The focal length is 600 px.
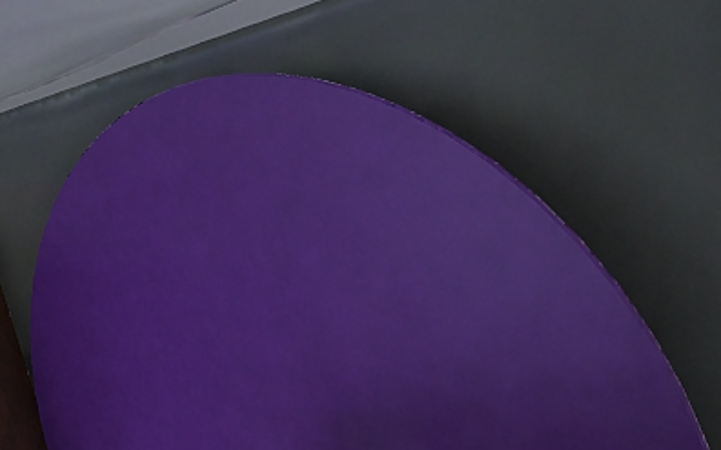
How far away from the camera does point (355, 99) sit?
0.362ft

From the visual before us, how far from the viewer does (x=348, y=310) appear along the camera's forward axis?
0.120 meters

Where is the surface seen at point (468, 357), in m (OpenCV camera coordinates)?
(0.020, 0.024, 0.107)

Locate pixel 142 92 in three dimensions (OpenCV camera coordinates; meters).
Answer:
(-0.055, -0.034, 0.165)

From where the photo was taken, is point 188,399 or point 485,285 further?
point 188,399

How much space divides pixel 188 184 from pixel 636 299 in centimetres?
10.3

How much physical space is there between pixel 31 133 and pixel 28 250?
0.035m

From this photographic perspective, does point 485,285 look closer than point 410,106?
Yes

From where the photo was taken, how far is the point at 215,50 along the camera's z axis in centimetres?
15.4

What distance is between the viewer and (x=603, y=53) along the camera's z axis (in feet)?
0.393

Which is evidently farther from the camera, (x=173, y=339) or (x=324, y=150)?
(x=173, y=339)

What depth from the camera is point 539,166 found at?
0.128 metres

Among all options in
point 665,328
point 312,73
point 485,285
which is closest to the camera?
point 485,285

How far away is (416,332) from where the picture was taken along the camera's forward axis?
11.2cm

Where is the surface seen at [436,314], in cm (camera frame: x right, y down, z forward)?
(1.4, 1.7, 10.9)

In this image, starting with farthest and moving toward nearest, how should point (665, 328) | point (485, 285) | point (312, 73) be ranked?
point (312, 73) → point (665, 328) → point (485, 285)

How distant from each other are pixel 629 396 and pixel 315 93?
0.253ft

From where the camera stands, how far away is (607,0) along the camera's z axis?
0.387 ft

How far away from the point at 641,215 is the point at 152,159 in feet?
0.361

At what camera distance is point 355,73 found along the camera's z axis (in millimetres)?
141

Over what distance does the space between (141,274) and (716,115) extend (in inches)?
5.36

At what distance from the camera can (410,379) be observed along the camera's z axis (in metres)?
0.115

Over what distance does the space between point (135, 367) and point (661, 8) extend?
0.498ft
